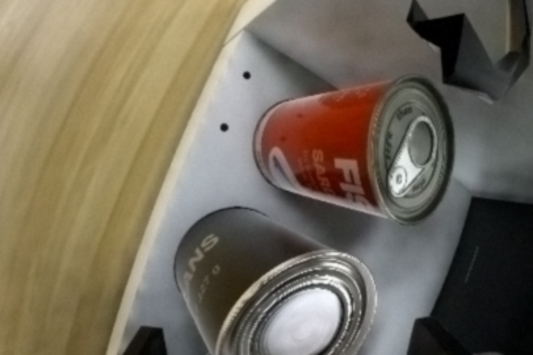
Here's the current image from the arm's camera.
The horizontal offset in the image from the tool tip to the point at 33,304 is 16.3 centimeters to the left.
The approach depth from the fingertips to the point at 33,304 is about 4.4 centimeters.
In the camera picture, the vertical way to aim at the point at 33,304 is down.
